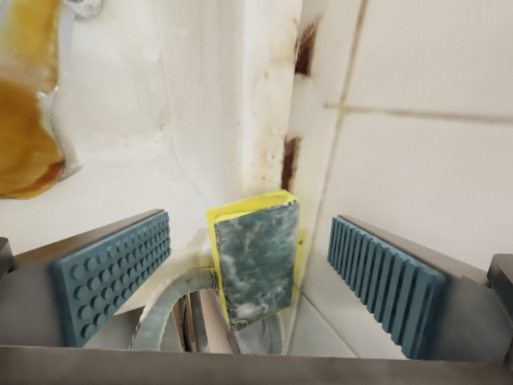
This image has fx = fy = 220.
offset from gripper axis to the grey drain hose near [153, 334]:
Left 6.0 centimetres / down 6.9 centimetres
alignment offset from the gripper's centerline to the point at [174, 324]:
Left 8.3 centimetres / down 13.1 centimetres
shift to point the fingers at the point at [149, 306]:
Left 6.9 centimetres / down 6.0 centimetres
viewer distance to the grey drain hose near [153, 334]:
13.8 centimetres
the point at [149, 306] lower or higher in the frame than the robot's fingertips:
Lower
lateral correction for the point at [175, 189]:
Left
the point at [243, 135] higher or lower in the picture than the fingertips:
Higher
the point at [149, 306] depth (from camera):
15.2 centimetres
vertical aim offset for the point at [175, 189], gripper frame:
Up 0.6 centimetres
